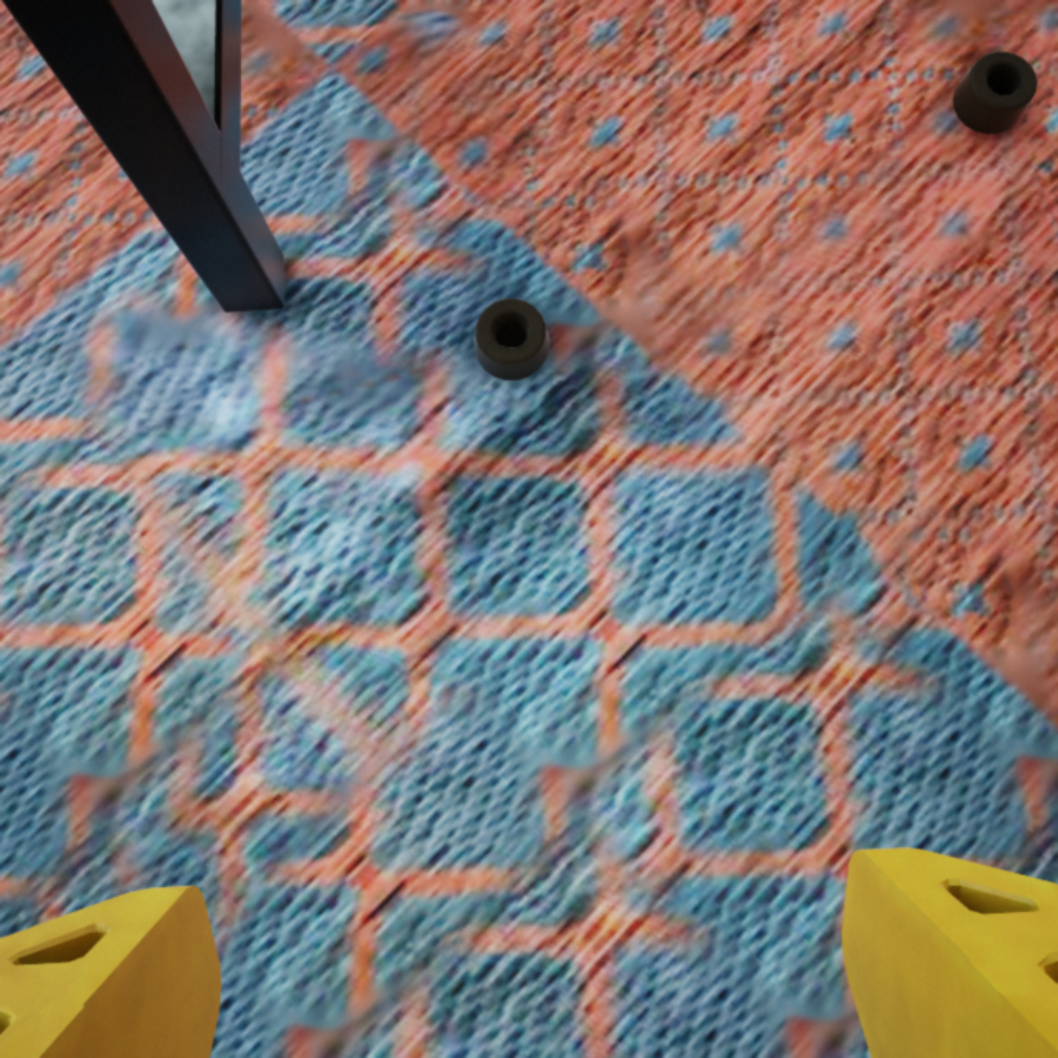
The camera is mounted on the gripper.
1. Measure the width of the small black hollow cylinder @ (988, 80) from the image. (Unit: millimeters) Leave out the unit.
25
2. Estimate the camera's range to the small black hollow cylinder @ (988, 80). (Unit: millimeters) Leave out the unit.
352
